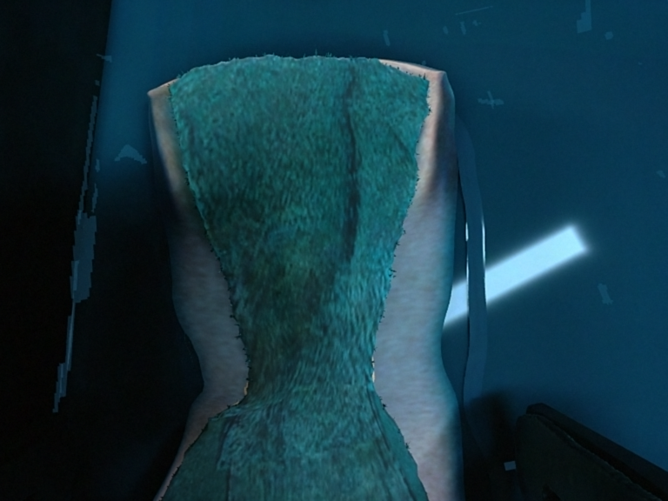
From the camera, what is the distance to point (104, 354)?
101 millimetres

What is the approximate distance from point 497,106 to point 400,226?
38mm

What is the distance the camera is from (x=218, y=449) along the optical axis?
87 mm

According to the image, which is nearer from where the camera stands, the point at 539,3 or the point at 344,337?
the point at 344,337

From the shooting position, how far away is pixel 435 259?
101 millimetres

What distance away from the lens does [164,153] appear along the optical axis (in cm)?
9.2

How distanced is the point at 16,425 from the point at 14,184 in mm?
42

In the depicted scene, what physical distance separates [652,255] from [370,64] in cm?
6.9

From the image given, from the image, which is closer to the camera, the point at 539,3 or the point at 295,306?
the point at 295,306

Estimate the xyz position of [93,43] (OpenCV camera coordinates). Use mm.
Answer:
(-49, -42, 102)

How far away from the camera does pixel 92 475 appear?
0.099 meters

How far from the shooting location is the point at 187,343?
0.333 feet

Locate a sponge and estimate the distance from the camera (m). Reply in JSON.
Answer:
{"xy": [293, 393], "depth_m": 0.090}

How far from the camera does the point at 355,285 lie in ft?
0.297

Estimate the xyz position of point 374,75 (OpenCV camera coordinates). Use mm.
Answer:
(7, -31, 91)

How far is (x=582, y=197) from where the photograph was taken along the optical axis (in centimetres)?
10.8

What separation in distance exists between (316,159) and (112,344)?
0.182 feet

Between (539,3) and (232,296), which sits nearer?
(232,296)
